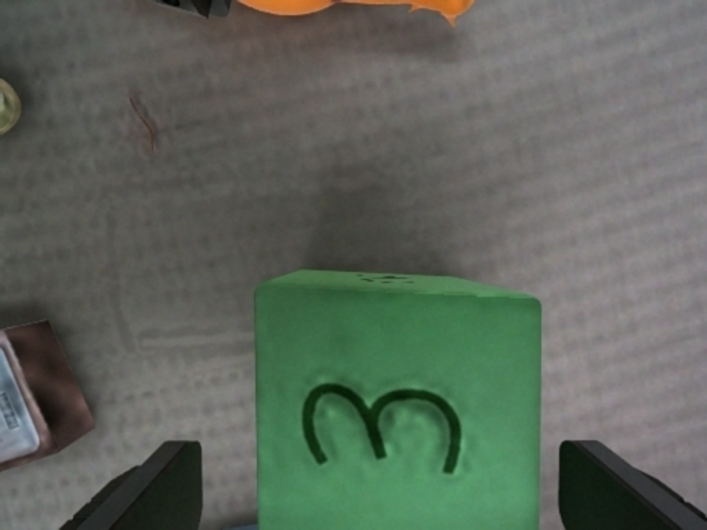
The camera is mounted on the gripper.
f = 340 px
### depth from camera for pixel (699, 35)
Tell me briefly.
Estimated at 15.0 centimeters.

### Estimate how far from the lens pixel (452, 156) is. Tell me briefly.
Maybe 15.2 centimeters.

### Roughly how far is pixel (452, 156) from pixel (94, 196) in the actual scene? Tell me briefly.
~15.9 centimeters

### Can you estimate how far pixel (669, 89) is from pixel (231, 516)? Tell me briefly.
Estimated: 27.3 centimeters.

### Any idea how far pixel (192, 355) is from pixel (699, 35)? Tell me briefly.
roughly 26.4 centimeters

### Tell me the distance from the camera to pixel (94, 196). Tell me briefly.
15.2 centimeters.

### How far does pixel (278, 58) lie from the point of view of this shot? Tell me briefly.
Maybe 15.0 centimeters.

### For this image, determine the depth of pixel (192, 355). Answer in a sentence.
Pixel (192, 355) sits about 15.4 centimeters away.

